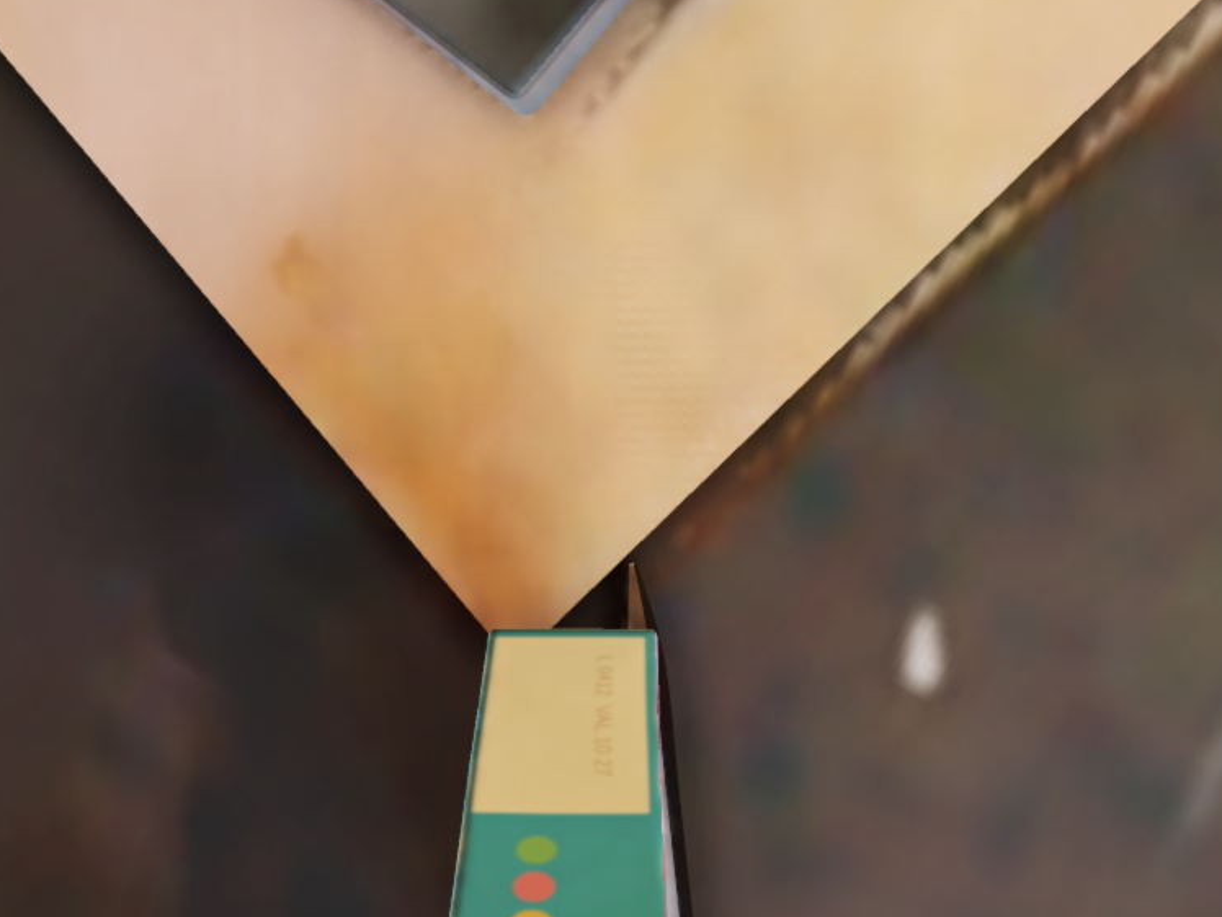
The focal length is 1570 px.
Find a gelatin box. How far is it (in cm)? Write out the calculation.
Position in the image: (577, 836)
Opposite edges: (456, 864), (664, 864)
Size in the image = 664 − 456 = 208 px
Actual size ≈ 2.6 cm
Distance = focal length × actual size / size in the image = 1570 × 2.6 / 208 = 19.6 cm
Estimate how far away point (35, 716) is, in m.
0.287
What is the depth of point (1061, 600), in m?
0.275
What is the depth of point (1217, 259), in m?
0.276
